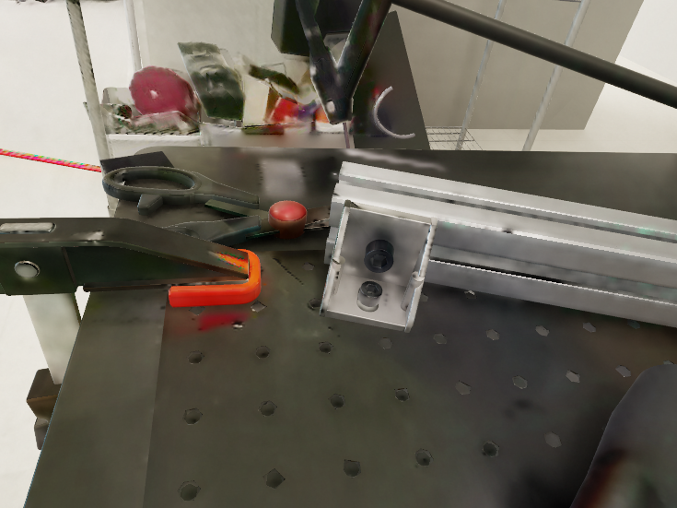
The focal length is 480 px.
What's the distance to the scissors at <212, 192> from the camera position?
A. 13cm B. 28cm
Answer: B. 28cm
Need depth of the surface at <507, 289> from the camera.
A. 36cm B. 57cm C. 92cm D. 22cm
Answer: D. 22cm
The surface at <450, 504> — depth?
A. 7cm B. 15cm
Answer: B. 15cm
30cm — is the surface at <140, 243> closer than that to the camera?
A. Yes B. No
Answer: A. Yes
